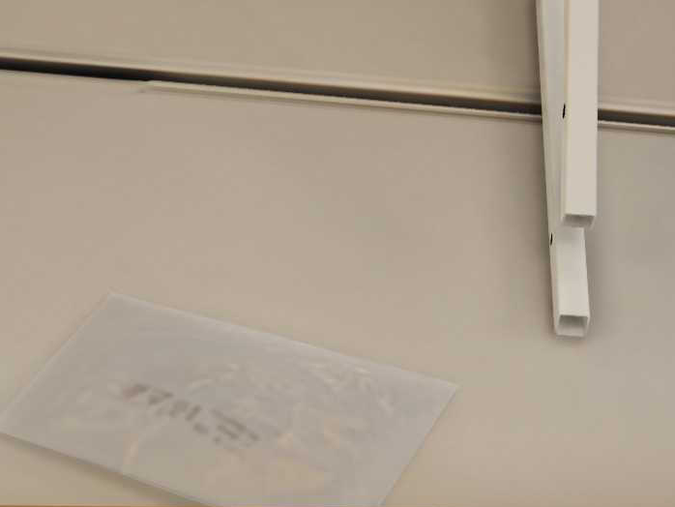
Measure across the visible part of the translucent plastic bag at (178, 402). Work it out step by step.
Actual size ≈ 17.6 cm
Opposite edges: (44, 366), (406, 465)
Size in pixels = √((406 − 44)² + (465 − 366)²) = 375 px
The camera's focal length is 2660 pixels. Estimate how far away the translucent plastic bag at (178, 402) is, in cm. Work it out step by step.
Distance = focal length × actual size / size in pixels = 2660 × 17.6 / 375 = 124.8 cm
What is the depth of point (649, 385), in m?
1.273
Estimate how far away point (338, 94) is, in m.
1.401
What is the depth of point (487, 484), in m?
1.223
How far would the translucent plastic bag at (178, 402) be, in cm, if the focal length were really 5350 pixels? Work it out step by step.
Distance = focal length × actual size / size in pixels = 5350 × 17.6 / 375 = 251.1 cm
